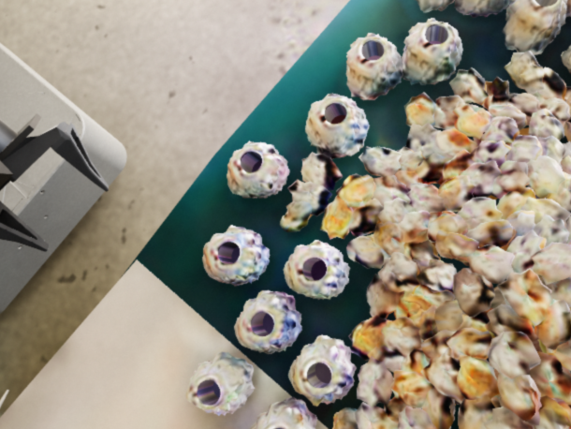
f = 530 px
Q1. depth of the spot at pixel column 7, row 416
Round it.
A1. 38 centimetres

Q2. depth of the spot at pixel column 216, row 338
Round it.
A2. 37 centimetres

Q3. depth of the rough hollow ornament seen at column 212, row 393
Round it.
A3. 34 centimetres

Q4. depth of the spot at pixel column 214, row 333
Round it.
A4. 37 centimetres

